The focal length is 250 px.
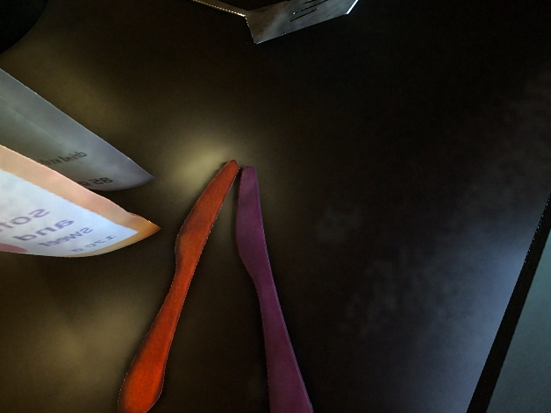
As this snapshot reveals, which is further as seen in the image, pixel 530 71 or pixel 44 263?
pixel 44 263

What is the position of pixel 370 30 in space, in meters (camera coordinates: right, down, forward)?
(0.080, -0.149, 0.207)

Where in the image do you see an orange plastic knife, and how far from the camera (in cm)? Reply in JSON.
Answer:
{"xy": [191, 234], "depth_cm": 17.8}

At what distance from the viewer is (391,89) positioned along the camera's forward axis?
189 mm

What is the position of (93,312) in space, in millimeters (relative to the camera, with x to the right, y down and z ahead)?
(-133, 77, 180)

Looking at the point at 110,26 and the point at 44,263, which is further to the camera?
the point at 110,26

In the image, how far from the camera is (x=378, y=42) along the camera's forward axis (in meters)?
0.203

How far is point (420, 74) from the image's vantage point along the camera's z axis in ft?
0.616

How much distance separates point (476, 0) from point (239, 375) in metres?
0.330

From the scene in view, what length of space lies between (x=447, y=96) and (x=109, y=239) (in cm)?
25.9

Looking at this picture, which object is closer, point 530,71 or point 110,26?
point 530,71

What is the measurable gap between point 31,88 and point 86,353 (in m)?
0.276

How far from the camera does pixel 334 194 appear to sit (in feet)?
0.570

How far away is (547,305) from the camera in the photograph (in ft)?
1.256

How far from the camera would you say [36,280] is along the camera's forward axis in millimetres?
195

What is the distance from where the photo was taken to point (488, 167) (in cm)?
16.1

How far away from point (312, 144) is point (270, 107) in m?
0.050

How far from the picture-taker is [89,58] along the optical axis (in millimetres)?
258

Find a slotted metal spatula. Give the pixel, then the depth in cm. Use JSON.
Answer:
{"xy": [272, 18], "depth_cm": 22.6}

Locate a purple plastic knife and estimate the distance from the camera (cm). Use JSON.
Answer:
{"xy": [285, 401], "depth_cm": 14.0}
